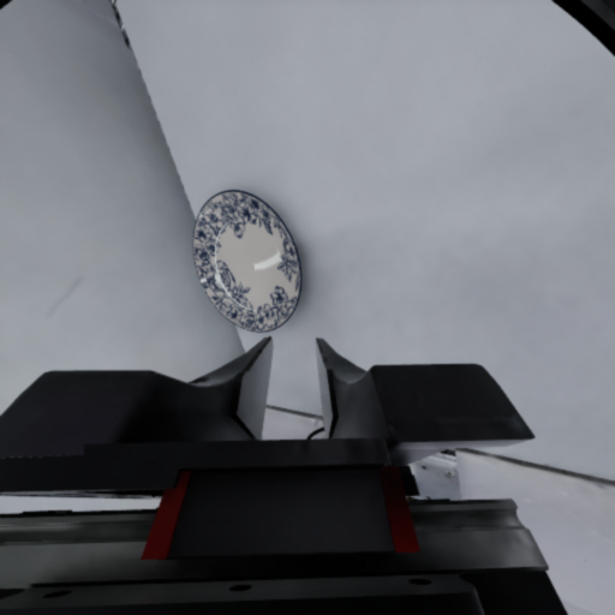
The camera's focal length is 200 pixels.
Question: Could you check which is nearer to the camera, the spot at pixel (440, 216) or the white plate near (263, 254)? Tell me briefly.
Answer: The spot at pixel (440, 216) is nearer the lens.

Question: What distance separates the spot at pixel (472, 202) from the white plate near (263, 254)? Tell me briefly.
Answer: The distance is about 0.252 m.

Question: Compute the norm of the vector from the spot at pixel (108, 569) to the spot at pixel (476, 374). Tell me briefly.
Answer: ~0.060 m

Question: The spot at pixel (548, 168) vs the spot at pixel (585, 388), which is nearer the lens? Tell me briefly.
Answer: The nearer one is the spot at pixel (548, 168).

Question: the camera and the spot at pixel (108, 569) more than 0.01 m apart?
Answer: Yes.

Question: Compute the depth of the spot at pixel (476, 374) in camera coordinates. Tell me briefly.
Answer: It's about 0.036 m away.

